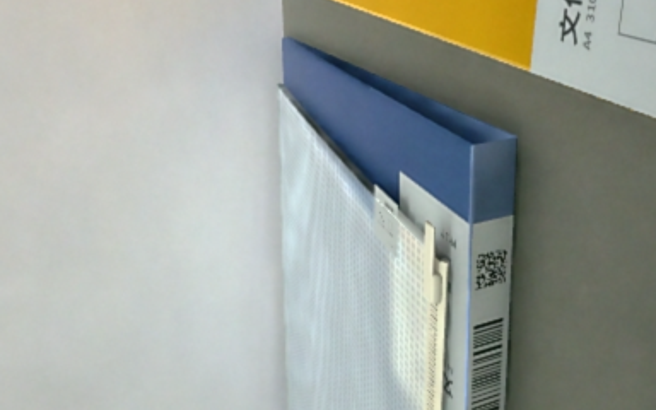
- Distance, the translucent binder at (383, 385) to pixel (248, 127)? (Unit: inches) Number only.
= 8.5
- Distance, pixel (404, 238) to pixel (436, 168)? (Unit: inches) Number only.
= 1.3
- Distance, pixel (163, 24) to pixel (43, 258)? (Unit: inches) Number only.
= 5.7
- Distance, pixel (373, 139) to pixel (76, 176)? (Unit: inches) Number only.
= 8.6
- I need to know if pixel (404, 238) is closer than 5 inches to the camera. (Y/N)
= N
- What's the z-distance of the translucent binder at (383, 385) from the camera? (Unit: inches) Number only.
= 13.0
